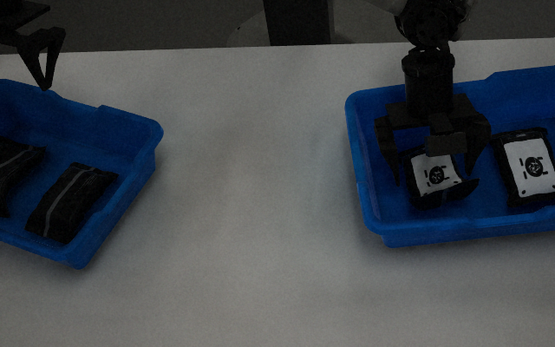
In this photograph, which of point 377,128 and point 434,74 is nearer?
point 434,74

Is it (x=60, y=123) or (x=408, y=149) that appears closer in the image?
(x=408, y=149)

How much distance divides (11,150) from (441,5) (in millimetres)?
647

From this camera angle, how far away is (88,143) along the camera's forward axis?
1.037 meters

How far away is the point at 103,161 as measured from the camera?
1.017 meters

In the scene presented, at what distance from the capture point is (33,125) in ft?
3.525

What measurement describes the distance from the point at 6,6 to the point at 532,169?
0.675 meters

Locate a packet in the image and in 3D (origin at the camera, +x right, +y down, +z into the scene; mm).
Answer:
[59, 209], at (-295, 49, 928)

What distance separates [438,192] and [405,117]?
0.334ft

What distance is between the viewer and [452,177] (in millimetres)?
865

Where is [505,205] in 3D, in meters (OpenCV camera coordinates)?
(0.291, 0.040, 0.878)

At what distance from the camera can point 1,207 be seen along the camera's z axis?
96.3 cm

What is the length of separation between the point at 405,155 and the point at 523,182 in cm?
15.9

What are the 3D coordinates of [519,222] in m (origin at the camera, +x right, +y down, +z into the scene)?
(0.276, 0.056, 0.784)

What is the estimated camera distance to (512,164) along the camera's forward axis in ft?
2.904

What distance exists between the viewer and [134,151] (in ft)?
3.271

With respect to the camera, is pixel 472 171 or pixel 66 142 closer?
pixel 472 171

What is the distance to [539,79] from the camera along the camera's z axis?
0.923m
